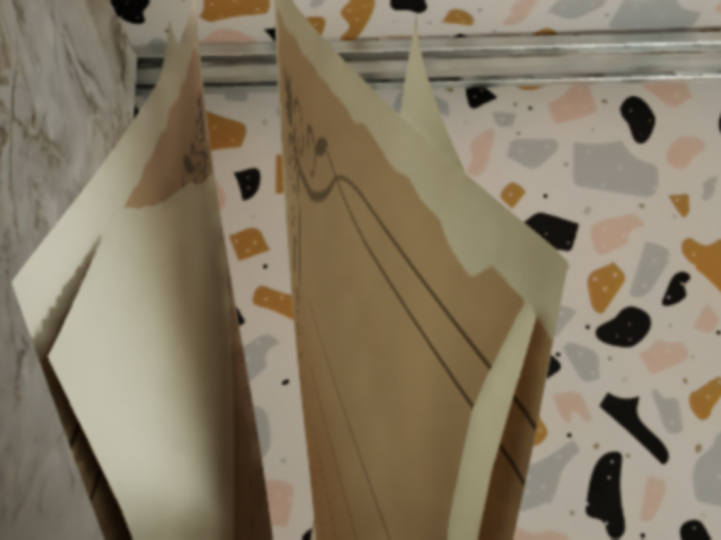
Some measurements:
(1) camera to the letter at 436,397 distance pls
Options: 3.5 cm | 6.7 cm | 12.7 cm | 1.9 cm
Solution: 6.7 cm
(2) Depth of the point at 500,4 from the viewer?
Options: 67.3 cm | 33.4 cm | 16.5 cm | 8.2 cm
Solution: 67.3 cm
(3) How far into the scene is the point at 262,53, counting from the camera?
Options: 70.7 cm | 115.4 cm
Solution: 70.7 cm
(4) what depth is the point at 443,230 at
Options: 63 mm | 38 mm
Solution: 63 mm
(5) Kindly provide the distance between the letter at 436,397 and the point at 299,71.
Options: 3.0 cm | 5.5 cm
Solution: 5.5 cm
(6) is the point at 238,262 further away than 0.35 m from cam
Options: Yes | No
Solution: Yes
